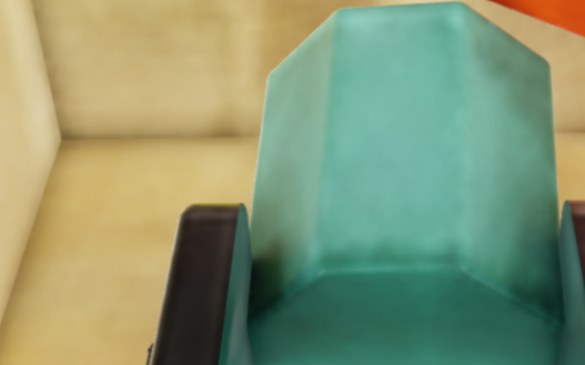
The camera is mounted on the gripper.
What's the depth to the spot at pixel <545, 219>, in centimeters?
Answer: 14 cm
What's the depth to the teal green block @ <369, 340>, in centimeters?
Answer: 14 cm
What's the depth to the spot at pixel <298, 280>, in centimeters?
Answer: 13 cm
